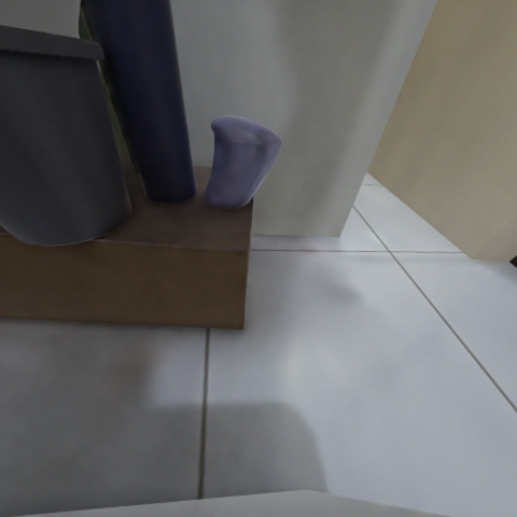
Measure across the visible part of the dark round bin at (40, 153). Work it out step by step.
True size ≈ 16.9 cm
Edges: (25, 29), (25, 243)
Apparent size = 243 - 29 = 214 px
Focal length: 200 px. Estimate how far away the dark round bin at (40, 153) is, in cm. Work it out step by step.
Depth = focal length * true size / apparent size = 200 * 16.9 / 214 = 15.8 cm
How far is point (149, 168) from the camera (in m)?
0.26
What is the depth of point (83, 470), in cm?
22.4
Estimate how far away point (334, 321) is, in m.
0.40
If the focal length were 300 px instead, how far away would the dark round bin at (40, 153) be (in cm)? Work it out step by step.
Depth = focal length * true size / apparent size = 300 * 16.9 / 214 = 23.7 cm
